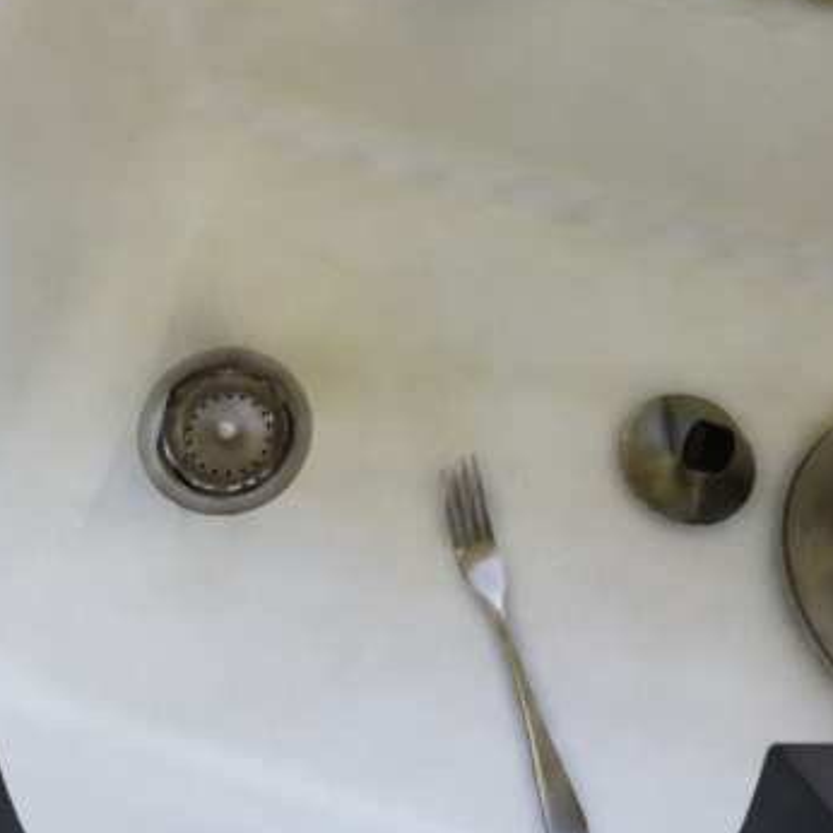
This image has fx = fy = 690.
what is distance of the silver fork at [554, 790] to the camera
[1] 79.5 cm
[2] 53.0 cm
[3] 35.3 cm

[3]

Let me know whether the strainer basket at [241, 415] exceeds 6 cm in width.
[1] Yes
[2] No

[1]

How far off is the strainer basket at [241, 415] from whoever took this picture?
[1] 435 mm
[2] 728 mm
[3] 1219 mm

[1]

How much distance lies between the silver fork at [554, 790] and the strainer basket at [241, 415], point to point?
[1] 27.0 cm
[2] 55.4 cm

[1]

